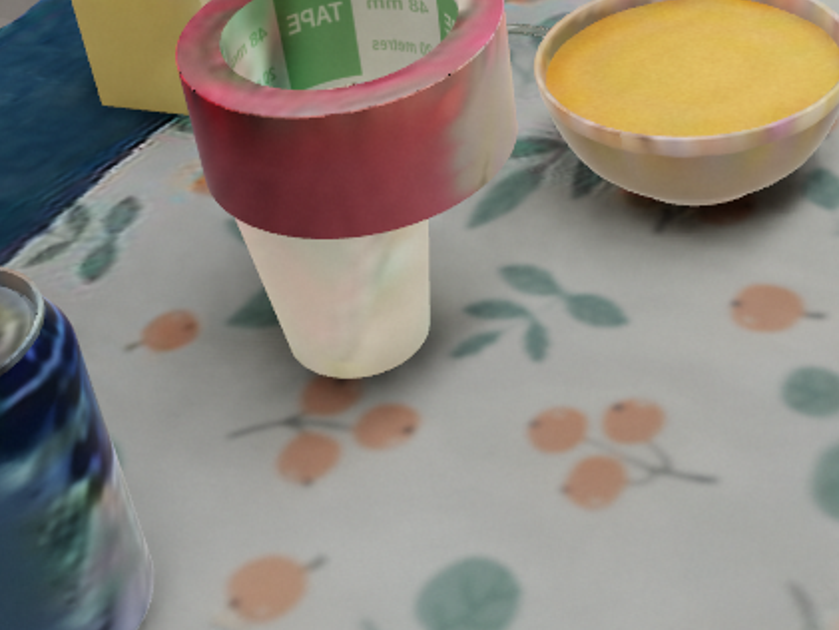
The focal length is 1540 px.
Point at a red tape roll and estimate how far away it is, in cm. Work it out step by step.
Position in the image: (457, 126)
Endpoints: (191, 126), (510, 62)
Size in the image = sqrt((510 - 191)**2 + (126 - 62)**2) = 325 px
Real size ~ 10.2 cm
Depth = focal length * real size / size in the image = 1540 * 10.2 / 325 = 48.3 cm
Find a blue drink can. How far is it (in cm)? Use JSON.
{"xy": [36, 597], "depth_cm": 43.3}
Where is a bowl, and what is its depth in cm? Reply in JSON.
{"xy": [658, 164], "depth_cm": 55.0}
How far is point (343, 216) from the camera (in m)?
0.471
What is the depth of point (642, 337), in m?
0.534
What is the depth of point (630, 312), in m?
0.546
